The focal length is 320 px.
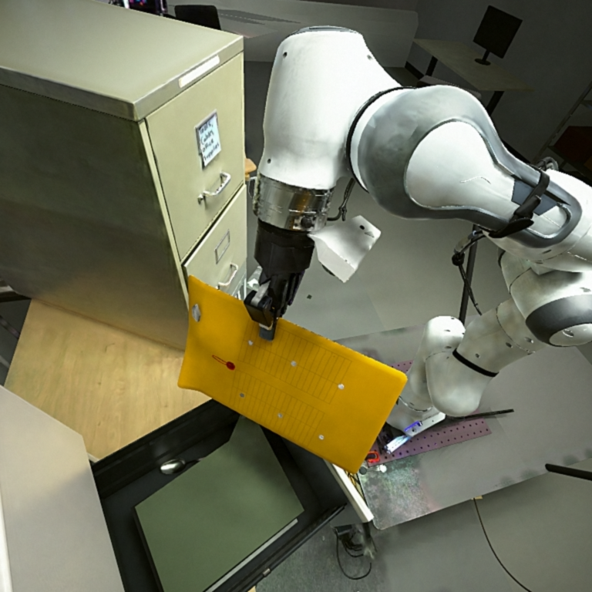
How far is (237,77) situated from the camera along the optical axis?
0.69 metres

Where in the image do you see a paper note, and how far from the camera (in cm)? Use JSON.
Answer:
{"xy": [208, 148], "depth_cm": 65.9}

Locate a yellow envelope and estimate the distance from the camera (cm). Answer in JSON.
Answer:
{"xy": [287, 395], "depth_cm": 50.7}

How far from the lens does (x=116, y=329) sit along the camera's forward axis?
1069 mm

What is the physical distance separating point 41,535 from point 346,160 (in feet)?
1.62

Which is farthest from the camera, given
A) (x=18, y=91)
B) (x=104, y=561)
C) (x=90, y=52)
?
(x=90, y=52)

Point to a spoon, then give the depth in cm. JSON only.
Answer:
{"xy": [167, 466], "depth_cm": 78.8}

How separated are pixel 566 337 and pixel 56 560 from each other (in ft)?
2.25

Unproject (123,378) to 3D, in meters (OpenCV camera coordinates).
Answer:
(-0.526, 0.253, 0.972)

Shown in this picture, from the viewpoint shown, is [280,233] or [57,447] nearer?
[280,233]

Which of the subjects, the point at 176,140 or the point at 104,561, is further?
the point at 176,140

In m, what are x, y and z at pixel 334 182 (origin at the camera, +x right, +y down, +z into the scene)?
(0.042, -0.122, 0.342)

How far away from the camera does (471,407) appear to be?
0.69m

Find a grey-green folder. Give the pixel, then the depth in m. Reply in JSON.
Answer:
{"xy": [203, 543], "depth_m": 0.649}

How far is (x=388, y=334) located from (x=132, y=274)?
94.7 cm

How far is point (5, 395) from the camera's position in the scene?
14.82 inches

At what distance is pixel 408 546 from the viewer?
1525 millimetres

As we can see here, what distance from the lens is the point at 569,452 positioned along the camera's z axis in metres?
1.07

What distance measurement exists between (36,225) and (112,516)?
69.0 centimetres

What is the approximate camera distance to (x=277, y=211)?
1.098ft

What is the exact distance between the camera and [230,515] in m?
0.68
